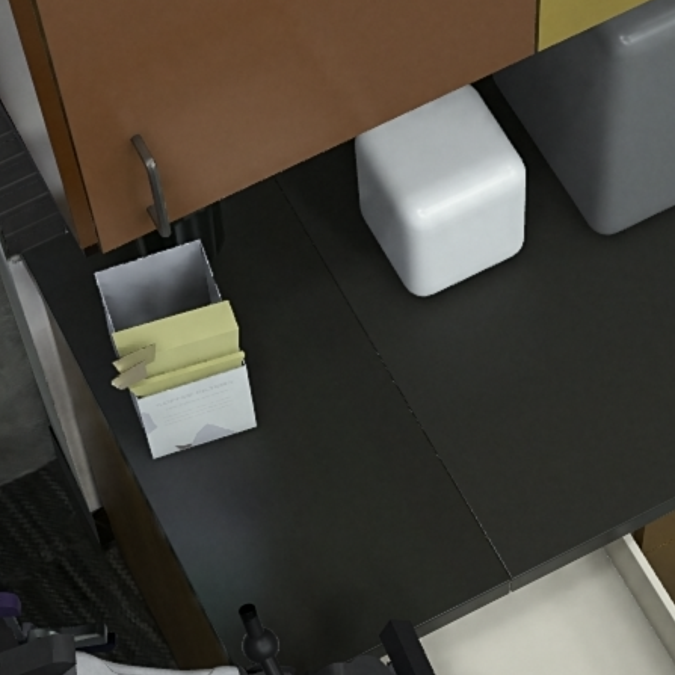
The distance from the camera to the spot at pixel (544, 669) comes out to 281 cm.
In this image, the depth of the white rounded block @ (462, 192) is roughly 269 cm.
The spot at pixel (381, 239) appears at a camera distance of 283 cm.
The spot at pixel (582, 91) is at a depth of 266 cm.
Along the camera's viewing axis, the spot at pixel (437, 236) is 271 cm out.
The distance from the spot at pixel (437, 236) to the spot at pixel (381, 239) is 13 cm.
